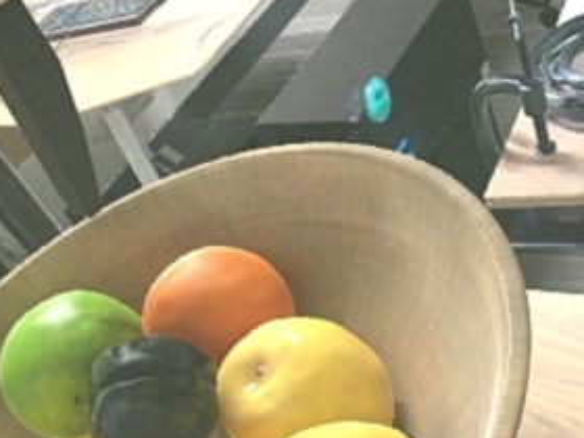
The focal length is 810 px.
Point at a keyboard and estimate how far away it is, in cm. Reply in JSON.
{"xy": [128, 7], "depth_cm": 156.5}
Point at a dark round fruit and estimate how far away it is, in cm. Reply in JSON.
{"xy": [161, 414], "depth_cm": 33.1}
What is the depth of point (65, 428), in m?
0.386
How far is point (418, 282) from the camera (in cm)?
37.9
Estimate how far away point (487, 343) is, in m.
0.313
